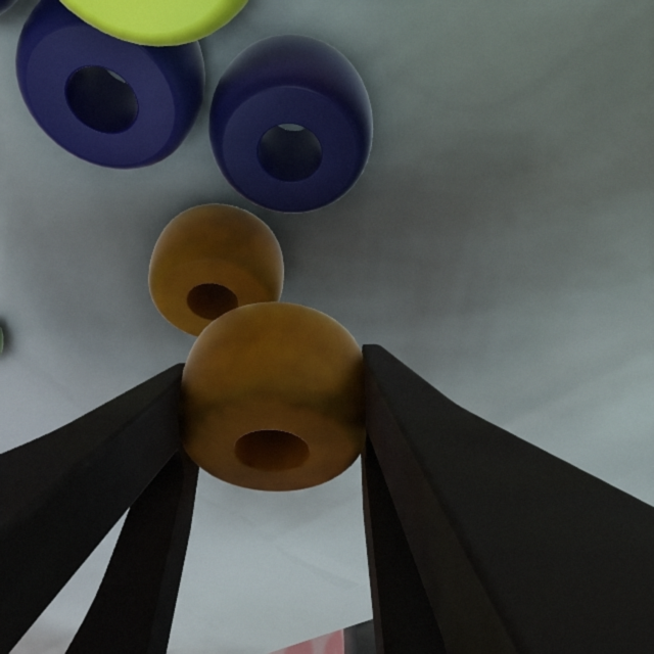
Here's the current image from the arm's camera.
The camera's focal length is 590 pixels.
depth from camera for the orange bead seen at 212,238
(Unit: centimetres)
The depth of the orange bead seen at 212,238 is 11.6 centimetres.
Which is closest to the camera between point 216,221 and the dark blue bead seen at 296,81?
Out of point 216,221 and the dark blue bead seen at 296,81, closest to the camera is the dark blue bead seen at 296,81.
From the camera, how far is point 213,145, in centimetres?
The z-distance from the camera to point 213,145 is 9.9 centimetres.
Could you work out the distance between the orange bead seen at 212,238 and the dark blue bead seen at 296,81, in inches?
The vector from the orange bead seen at 212,238 to the dark blue bead seen at 296,81 has a length of 1.5 inches.
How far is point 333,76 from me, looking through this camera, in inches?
Point 333,76 sits 3.7 inches from the camera.
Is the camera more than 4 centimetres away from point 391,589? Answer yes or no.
Yes
